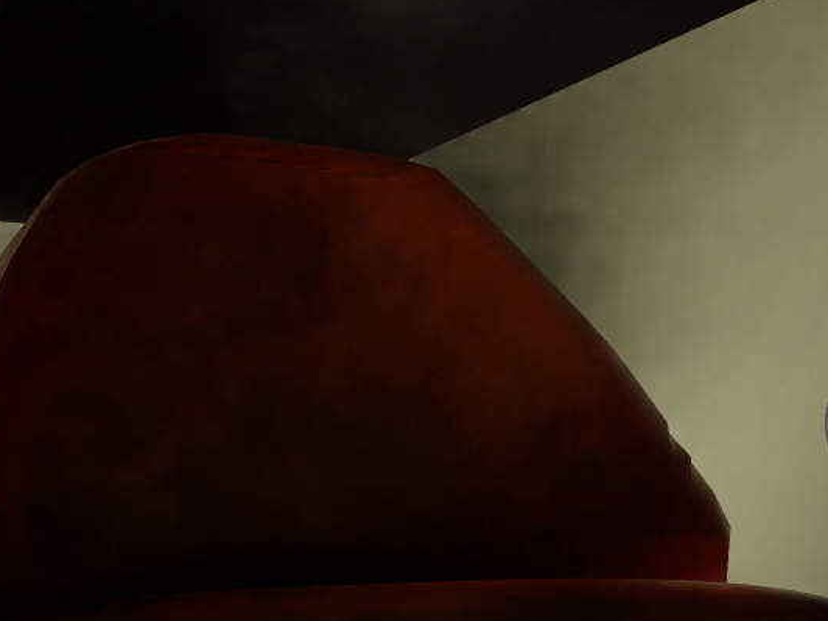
Query: How far are you from the spot at pixel <772, 408>? Measure from the fingertips. I need it in cm.
Result: roughly 17.7 cm
Query: Fingertips to the spot at pixel <453, 159>: how far, in cm?
Result: roughly 11.8 cm
